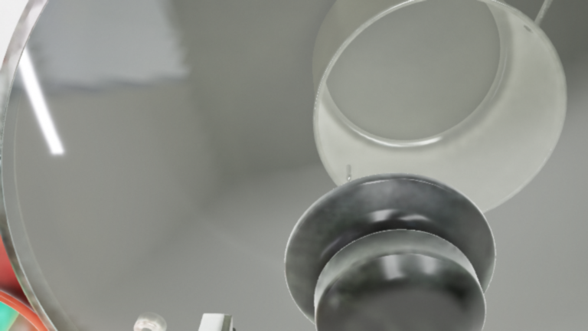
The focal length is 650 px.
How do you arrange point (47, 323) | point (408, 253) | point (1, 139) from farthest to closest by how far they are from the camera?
1. point (47, 323)
2. point (1, 139)
3. point (408, 253)

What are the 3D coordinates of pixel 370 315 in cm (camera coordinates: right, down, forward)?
(1.9, 3.8, 16.2)

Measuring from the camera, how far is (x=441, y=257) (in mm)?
160

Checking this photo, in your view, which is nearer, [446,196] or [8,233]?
[446,196]

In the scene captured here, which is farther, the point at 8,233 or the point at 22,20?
the point at 8,233

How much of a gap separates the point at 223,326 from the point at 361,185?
5.7cm

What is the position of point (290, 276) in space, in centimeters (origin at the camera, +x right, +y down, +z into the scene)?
(-0.1, 3.2, 18.9)

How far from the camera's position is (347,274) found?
0.161 m

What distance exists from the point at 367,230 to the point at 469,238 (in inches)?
1.17

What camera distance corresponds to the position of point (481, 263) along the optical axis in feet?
0.609

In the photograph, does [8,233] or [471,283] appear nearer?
[471,283]

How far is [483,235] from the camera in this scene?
182mm

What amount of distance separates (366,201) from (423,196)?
15 millimetres

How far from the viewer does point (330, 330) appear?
6.61 inches

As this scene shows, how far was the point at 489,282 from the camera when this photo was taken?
0.626 feet

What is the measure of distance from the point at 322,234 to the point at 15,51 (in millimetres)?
98

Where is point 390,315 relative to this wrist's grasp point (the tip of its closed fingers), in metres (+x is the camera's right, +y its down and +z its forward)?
(-0.003, -0.006, -0.003)

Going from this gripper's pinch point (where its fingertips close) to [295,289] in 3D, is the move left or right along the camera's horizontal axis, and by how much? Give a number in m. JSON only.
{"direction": "left", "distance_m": 0.027}

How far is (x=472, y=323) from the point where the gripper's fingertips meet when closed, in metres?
0.018

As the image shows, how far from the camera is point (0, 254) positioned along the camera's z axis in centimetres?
28.2

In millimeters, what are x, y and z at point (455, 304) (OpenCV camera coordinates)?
(40, 35, 162)

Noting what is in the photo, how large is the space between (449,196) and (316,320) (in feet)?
0.160

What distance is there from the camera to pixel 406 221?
0.575ft

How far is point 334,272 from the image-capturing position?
0.541 ft

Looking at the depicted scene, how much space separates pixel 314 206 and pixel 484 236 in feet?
0.160

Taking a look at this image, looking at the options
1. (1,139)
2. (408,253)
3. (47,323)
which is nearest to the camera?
(408,253)
